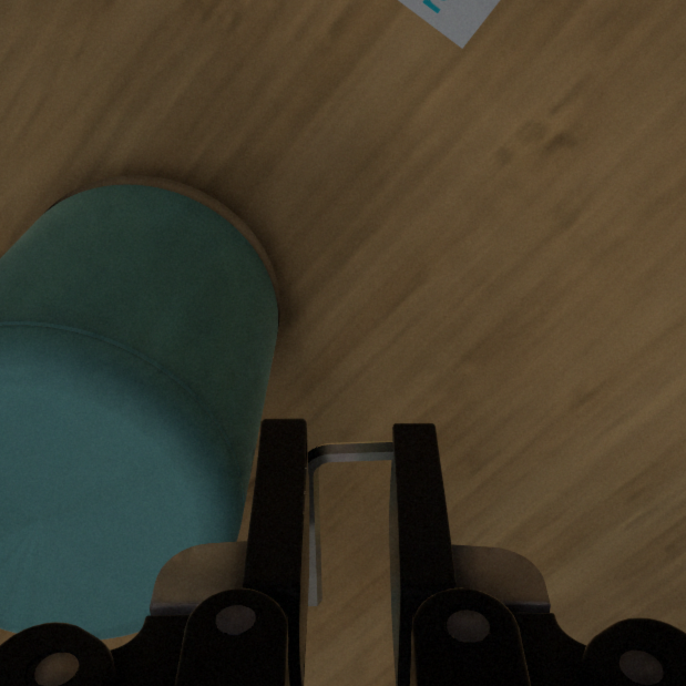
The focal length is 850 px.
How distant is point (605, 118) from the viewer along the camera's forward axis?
0.26 meters

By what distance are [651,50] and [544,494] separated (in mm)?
166

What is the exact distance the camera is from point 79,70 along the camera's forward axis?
0.842 ft

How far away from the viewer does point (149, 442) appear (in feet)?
0.60

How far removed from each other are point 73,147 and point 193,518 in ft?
0.45

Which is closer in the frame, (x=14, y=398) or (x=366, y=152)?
(x=14, y=398)

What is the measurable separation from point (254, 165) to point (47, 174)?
0.07 meters

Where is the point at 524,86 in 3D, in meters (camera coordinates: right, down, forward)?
(0.055, -0.077, 0.256)

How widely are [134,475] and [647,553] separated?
238 millimetres

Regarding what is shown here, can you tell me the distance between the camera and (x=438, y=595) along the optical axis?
0.10 meters

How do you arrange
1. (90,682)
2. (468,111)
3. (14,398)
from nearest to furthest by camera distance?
(90,682) < (14,398) < (468,111)

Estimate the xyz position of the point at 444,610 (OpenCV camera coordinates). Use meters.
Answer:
(0.012, 0.031, 0.098)

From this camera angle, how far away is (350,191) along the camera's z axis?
0.895 feet

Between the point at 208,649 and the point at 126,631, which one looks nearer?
the point at 208,649

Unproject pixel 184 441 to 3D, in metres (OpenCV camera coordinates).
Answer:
(-0.034, 0.021, 0.183)

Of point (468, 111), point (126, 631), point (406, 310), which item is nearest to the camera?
point (126, 631)

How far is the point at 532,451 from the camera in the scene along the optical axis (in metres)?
0.32

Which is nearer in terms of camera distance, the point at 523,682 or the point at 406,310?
the point at 523,682

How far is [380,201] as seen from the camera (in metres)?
0.27

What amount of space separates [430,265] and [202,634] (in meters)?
0.20

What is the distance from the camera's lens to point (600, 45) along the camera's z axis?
0.25 meters

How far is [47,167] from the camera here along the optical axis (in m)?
0.27

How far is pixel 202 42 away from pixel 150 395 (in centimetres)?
12.4
